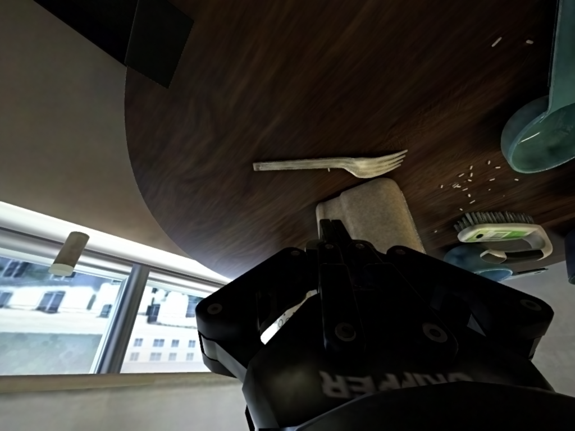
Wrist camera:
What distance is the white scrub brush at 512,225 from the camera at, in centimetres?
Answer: Its depth is about 30.9 centimetres.
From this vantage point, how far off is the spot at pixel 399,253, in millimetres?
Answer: The spot at pixel 399,253 sits about 118 millimetres away.
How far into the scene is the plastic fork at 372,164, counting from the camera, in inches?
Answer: 8.9 inches, roughly.
